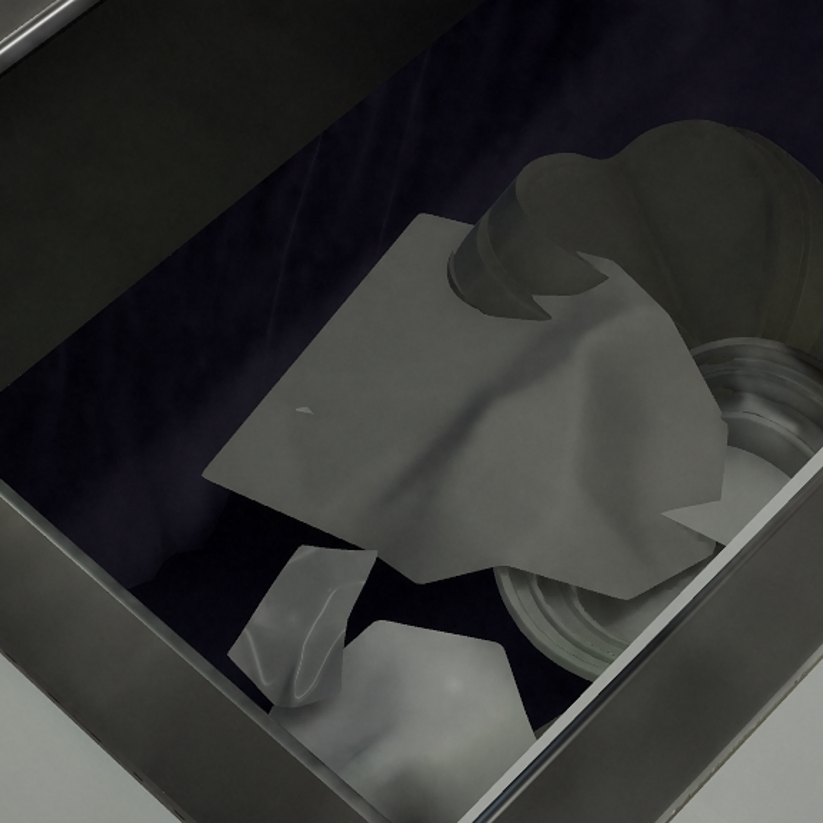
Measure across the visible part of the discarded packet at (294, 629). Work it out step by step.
True span ≈ 4.0 cm
Opposite edges: (275, 704), (317, 547)
Span in the image = √((317 - 275)² + (704 - 547)²) = 163 px
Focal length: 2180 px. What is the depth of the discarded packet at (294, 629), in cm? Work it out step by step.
Depth = focal length · true span / span in the image = 2180 · 4.0 / 163 = 53.5 cm
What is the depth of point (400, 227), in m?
0.687
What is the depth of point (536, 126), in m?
0.709
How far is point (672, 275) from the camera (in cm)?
57.5
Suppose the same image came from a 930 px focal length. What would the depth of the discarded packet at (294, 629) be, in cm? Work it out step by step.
Depth = focal length · true span / span in the image = 930 · 4.0 / 163 = 22.8 cm
